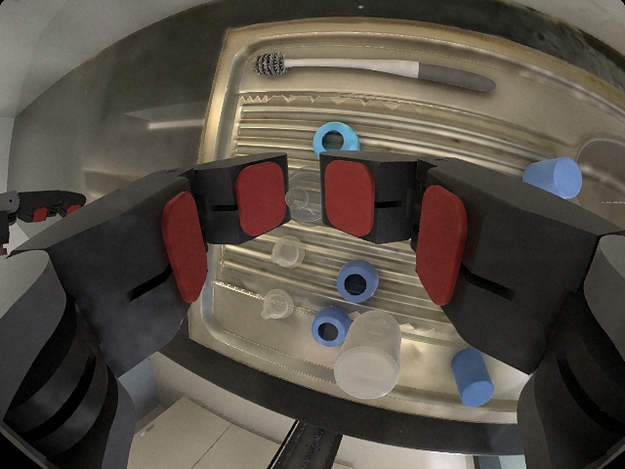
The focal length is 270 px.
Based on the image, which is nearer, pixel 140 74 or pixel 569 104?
pixel 569 104

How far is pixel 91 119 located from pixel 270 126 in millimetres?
478

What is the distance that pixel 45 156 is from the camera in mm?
544

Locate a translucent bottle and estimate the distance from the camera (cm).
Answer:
(376, 336), 20.3 cm

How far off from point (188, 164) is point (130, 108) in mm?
208

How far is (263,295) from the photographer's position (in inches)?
13.09

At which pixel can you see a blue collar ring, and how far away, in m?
[324,325], 0.283 m

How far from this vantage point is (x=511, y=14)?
6.91 inches

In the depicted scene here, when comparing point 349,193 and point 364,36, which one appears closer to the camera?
point 349,193

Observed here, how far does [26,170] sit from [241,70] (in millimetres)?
1205

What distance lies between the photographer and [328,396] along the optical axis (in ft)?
0.985

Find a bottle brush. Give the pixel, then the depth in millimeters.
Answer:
[417,70], 226 millimeters

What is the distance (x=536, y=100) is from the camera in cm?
20.1

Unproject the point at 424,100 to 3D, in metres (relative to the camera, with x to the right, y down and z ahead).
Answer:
(0.120, -0.144, 0.245)

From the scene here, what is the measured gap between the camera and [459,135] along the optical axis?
23.9cm

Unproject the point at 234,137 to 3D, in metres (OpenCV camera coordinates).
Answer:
(-0.101, -0.126, 0.322)

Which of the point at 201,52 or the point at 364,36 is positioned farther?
the point at 201,52

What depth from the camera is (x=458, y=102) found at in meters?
0.234

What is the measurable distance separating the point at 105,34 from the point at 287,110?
20.00 inches

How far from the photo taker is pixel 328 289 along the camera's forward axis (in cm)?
30.4
